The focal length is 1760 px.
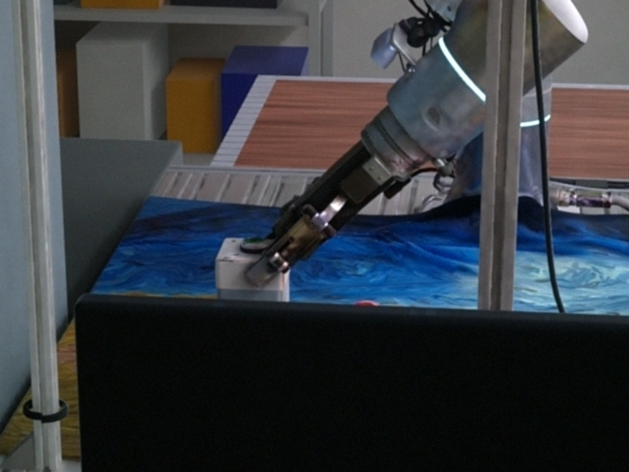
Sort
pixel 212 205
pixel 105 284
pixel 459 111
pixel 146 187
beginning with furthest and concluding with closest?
pixel 146 187 > pixel 212 205 > pixel 105 284 > pixel 459 111

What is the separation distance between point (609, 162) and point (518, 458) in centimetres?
197.4

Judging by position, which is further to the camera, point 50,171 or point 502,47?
point 50,171

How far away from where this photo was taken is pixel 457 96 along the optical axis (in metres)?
1.750

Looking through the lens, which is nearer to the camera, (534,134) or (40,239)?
(40,239)

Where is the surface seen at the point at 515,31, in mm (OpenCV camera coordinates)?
(160, -163, 1406)

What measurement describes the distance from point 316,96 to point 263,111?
0.496ft

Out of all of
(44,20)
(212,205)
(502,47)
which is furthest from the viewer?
(212,205)

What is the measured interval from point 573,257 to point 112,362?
3.983 ft

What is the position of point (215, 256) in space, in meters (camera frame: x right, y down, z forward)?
(-0.131, 0.028, 2.333)

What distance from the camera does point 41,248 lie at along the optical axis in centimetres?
168.1

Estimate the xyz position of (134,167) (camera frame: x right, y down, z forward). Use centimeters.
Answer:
(-29.8, -11.4, 292.1)

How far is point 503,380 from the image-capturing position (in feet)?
3.790

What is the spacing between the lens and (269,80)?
363.3 cm

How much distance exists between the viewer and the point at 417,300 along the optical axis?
7.173 ft

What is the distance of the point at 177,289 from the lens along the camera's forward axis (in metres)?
2.219

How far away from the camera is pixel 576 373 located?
114.8 cm

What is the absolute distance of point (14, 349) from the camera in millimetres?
1965

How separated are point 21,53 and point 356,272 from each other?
76.3 cm

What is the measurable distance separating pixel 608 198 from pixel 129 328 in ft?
4.365

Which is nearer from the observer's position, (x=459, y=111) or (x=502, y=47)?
(x=502, y=47)

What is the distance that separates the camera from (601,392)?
115.1 centimetres

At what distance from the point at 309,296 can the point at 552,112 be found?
133.0cm
